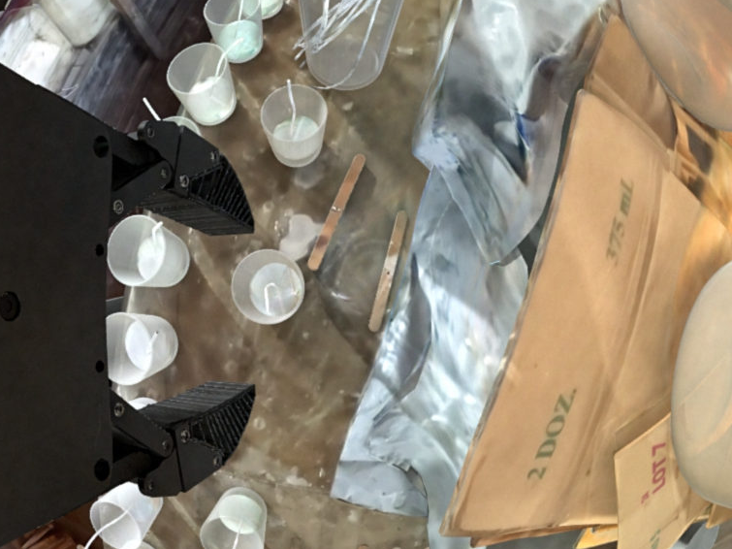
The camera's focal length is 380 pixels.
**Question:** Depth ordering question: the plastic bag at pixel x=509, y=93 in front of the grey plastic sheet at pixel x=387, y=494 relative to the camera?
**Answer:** yes

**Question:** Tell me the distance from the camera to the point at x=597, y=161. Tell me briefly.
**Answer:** Depth: 0.198 metres.

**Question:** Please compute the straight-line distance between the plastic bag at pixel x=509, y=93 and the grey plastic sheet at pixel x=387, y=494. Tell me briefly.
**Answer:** Around 0.370 metres.

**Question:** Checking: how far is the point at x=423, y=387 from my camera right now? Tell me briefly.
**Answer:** The point at x=423, y=387 sits about 0.317 metres away.

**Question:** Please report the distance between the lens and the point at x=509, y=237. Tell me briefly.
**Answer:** I'd say 0.273 metres.

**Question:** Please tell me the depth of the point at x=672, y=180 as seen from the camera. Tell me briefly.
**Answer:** I'd say 0.242 metres.

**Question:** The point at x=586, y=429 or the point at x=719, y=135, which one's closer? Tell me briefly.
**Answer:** Looks like the point at x=586, y=429.

